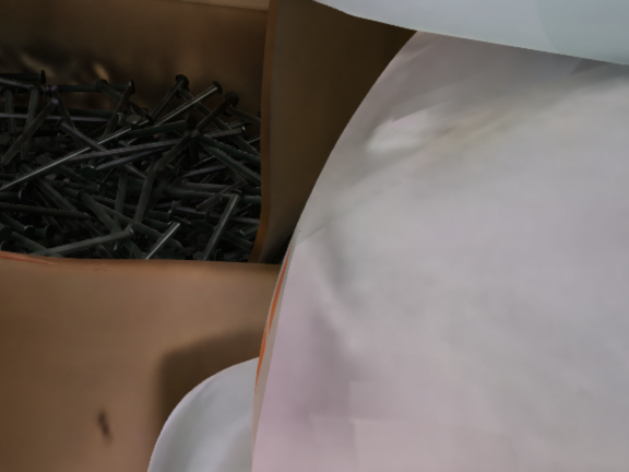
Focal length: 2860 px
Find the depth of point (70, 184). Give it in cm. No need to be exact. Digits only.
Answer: 116
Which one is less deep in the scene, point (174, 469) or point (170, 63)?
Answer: point (174, 469)
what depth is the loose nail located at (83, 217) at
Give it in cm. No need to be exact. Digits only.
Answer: 113
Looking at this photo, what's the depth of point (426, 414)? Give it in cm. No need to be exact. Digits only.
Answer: 56
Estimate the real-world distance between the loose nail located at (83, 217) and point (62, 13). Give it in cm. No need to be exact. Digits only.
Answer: 13
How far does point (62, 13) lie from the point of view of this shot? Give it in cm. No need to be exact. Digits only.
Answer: 122
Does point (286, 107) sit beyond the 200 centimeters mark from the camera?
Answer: no
